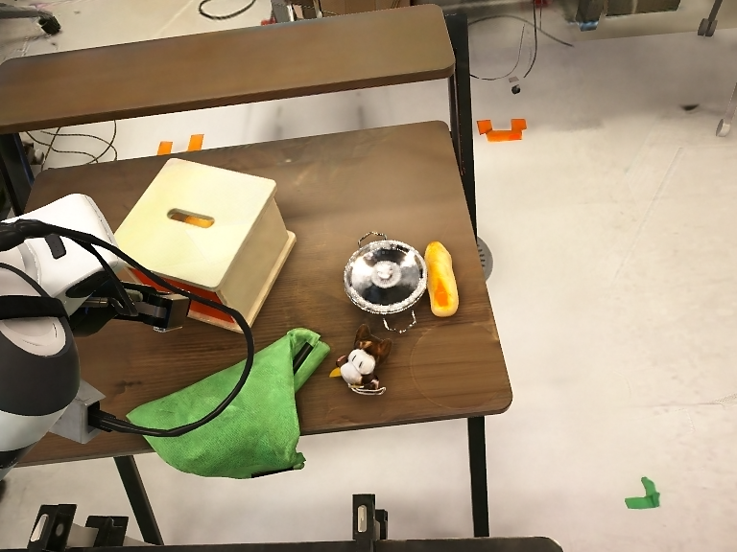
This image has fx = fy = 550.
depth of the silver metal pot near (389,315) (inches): 24.8
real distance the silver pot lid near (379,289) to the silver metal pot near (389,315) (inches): 1.3
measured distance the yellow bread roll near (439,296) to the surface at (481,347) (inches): 2.9
